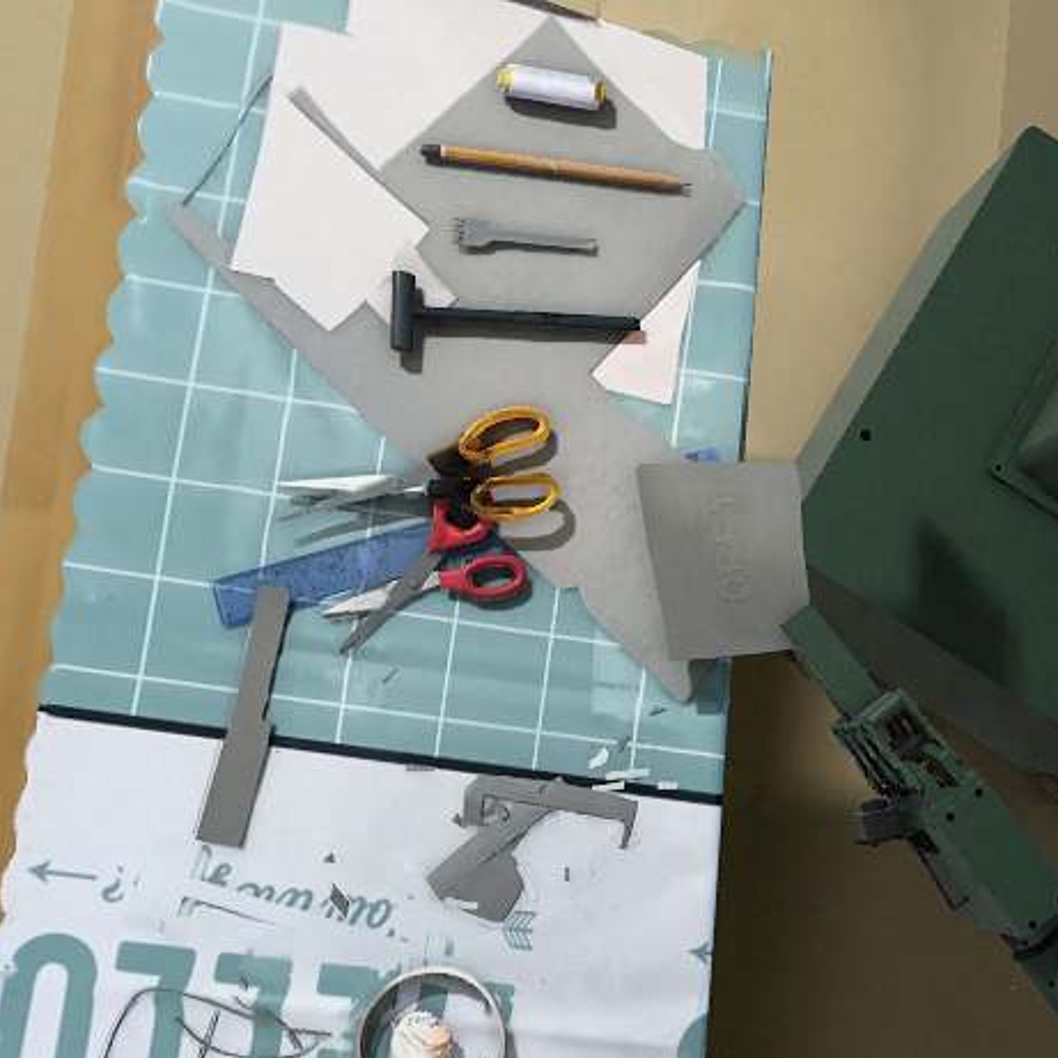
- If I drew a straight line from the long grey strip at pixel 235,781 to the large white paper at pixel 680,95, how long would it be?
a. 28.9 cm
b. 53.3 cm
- b. 53.3 cm
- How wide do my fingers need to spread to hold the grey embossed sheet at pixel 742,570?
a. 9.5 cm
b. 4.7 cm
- a. 9.5 cm
